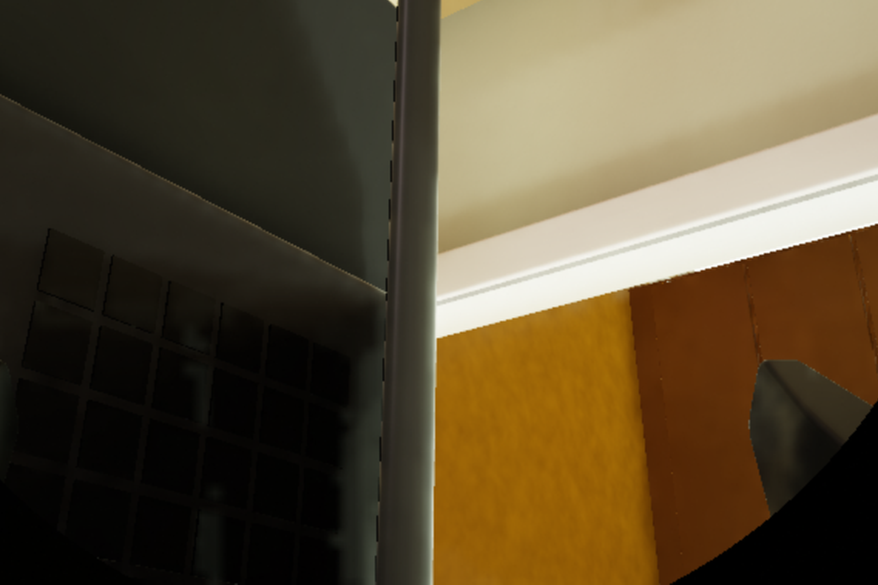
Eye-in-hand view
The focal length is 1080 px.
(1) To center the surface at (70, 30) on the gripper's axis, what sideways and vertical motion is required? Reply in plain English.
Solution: To center the surface at (70, 30) on the tool axis, the gripper moves 9.1cm left and 1.1cm down.
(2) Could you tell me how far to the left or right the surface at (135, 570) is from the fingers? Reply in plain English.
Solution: Measured left/right from the fingertips, the surface at (135, 570) sits 6.1cm left.
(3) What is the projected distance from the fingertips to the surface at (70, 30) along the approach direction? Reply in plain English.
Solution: The remaining forward travel before the fingers are even with the surface at (70, 30) is 19.0cm.
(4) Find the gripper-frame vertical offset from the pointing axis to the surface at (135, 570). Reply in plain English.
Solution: The up/down offset of the surface at (135, 570) from the tool axis, in the end effector's frame, is 11.1cm down.
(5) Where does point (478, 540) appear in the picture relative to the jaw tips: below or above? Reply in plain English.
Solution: In the picture, point (478, 540) is below the jaw tips.
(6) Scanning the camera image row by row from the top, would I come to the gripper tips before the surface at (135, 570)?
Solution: Yes.
